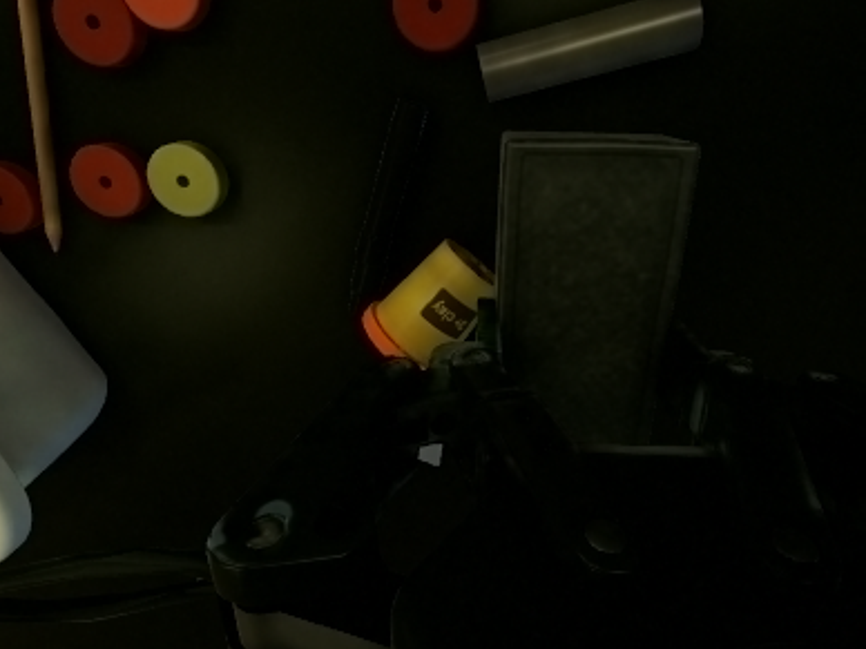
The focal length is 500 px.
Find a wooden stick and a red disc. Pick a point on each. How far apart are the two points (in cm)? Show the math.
Wooden stick: at (54, 221), depth ≈ 26.4 cm
Red disc: at (119, 168), depth ≈ 24.6 cm
Gap in the image plane ≈ 5.3 cm
Depth gap = 26.4 − 24.6 = 1.8 cm
Straight-line distance = √(gap in the image plane² + depth gap²) = √(5.3² + 1.8²) = 5.6 cm
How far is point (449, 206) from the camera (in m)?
0.255
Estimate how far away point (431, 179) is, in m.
0.250
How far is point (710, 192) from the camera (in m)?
0.245
